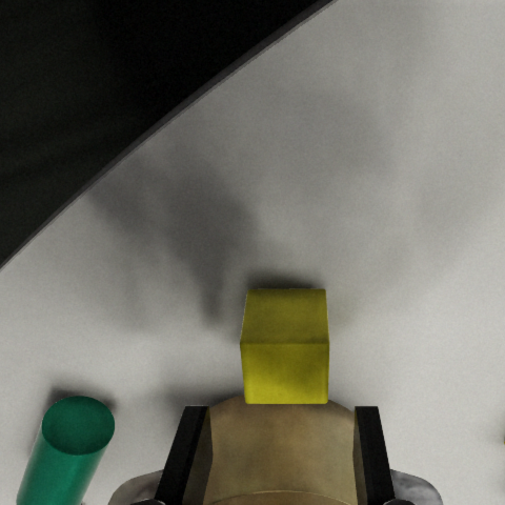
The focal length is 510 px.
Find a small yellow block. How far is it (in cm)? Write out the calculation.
Position in the image: (267, 357)
Edges: (285, 289), (285, 403)
Size in pixels = 403 - 289 = 114 px
Physical size: about 4.1 cm
Depth = focal length * physical size / size in pixels = 510 * 4.1 / 114 = 18.3 cm
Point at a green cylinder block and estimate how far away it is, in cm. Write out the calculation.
Position in the image: (73, 456)
Edges: (33, 444), (97, 466)
Size in pixels = sqrt((97 - 33)^2 + (466 - 444)^2) = 68 px
Physical size: about 2.8 cm
Depth = focal length * physical size / size in pixels = 510 * 2.8 / 68 = 21.0 cm
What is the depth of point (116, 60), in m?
0.813
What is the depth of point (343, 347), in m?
0.209
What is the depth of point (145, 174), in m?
0.167
